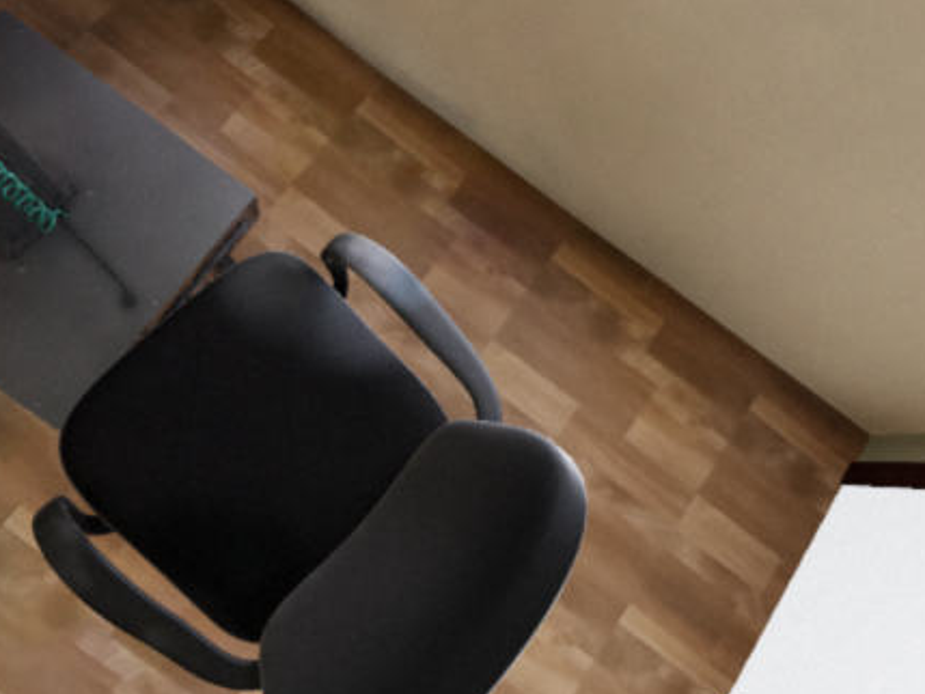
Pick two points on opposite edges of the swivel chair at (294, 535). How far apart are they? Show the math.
Real span ≈ 60.8 cm
Endpoints: (170, 660), (477, 353)
Span in pixels = √((477 - 170)² + (660 - 353)²) = 434 px
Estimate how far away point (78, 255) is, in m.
1.395
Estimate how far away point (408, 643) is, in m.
0.755
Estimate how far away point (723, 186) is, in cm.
152.8
